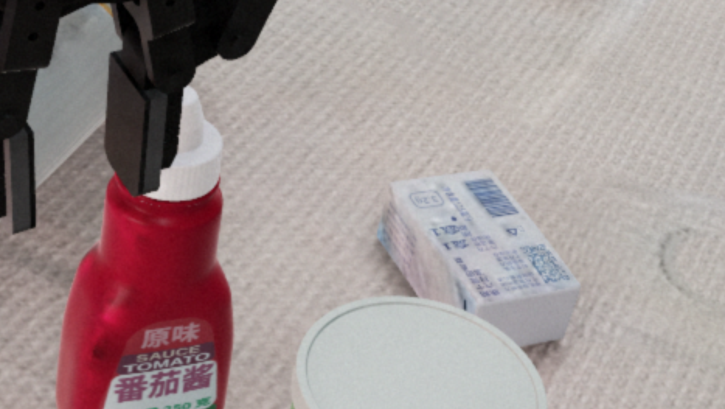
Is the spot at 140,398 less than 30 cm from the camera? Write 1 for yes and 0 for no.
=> 0
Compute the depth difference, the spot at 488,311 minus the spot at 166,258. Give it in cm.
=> 14.5 cm more distance.
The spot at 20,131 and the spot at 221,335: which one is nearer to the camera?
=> The spot at 20,131 sits closer.
